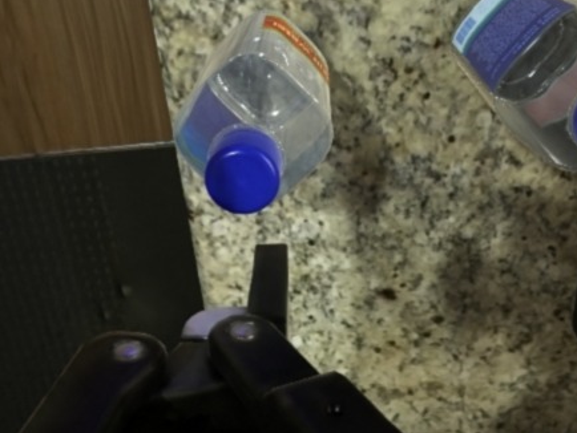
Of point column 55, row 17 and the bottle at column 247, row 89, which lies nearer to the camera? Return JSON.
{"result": "bottle at column 247, row 89"}
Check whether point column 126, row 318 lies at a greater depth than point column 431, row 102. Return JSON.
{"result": true}
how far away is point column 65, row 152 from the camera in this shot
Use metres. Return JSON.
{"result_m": 1.453}
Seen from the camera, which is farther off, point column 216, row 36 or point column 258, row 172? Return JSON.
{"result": "point column 216, row 36"}
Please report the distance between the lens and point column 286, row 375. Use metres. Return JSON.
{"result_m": 0.106}
